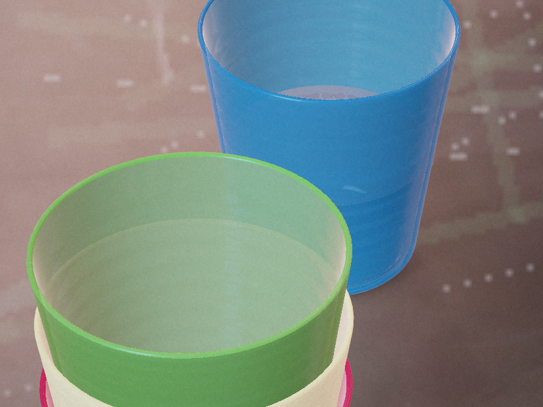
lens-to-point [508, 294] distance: 818 mm
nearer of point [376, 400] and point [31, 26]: point [376, 400]
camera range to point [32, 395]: 781 mm
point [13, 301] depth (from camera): 816 mm
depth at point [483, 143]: 880 mm
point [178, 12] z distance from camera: 943 mm
